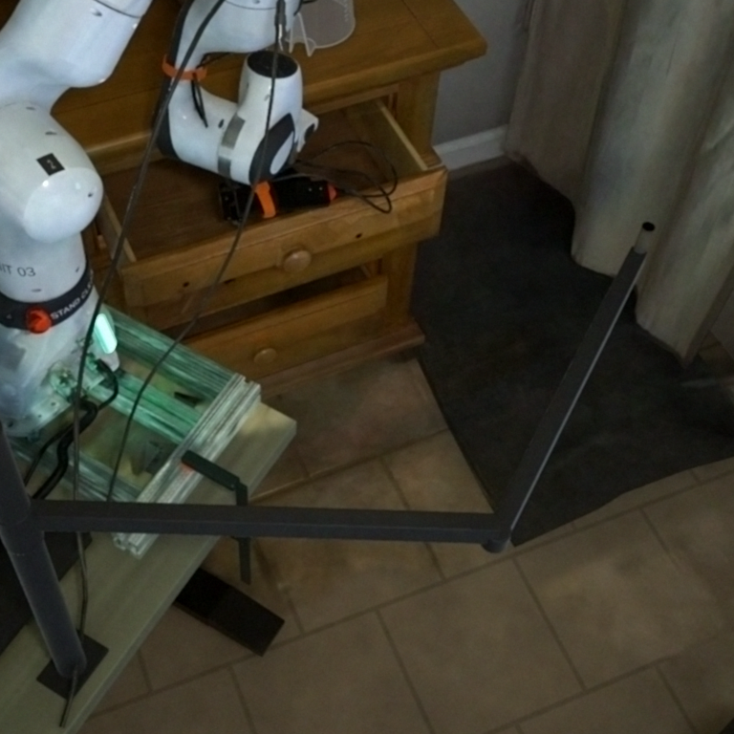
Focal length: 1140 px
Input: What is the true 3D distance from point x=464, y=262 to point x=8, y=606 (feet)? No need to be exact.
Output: 5 feet.
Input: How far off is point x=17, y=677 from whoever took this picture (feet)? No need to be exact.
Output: 4 feet.
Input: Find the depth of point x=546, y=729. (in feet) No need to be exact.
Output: 7 feet.
